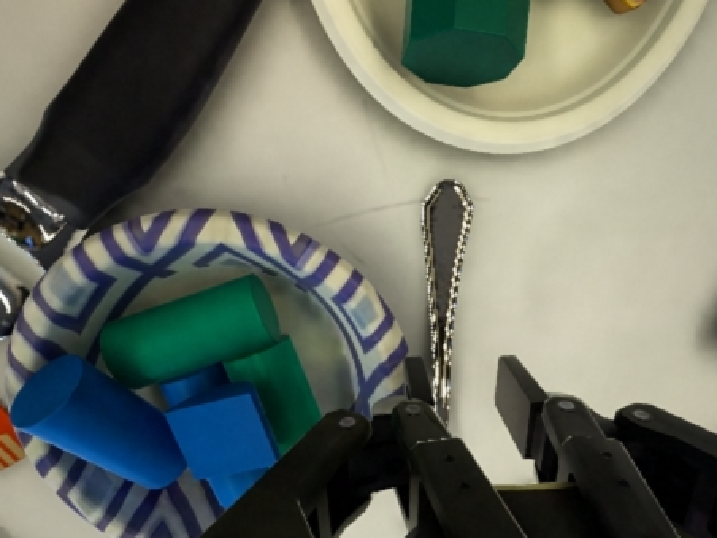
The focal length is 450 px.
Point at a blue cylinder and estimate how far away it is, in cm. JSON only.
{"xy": [141, 438], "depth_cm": 16.9}
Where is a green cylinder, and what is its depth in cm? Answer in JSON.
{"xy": [238, 319], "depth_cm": 16.4}
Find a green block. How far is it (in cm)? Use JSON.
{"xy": [470, 43], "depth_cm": 13.7}
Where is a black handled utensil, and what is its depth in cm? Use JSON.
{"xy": [186, 19], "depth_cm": 14.1}
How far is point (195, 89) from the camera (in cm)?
15.1
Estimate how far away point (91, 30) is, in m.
0.158
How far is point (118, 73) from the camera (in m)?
0.142
